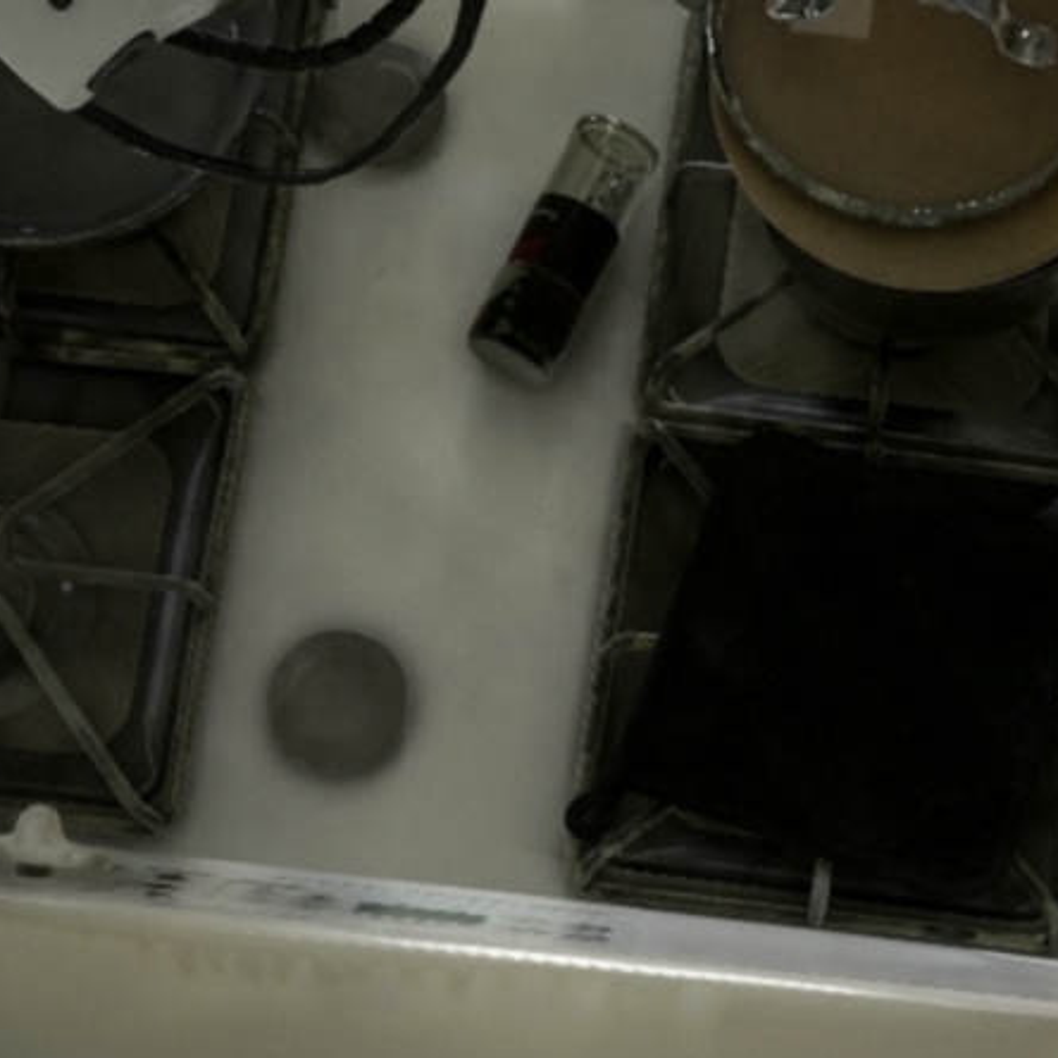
Actual length of the spice jar located at x=568, y=268, please.
I'd say 125 millimetres.
Need the farther of the black potholder located at x=868, y=701 and the knob located at x=32, y=844 from the camera.
The black potholder lies farther out.
Can the hand, opened 200 millimetres, get around the black potholder located at x=868, y=701?
Yes
In the real world, how wide is the spice jar located at x=568, y=268?
Something like 41 millimetres.
At what distance from the camera does the spice jar located at x=568, y=268 appear?
I'd estimate 1180 millimetres.
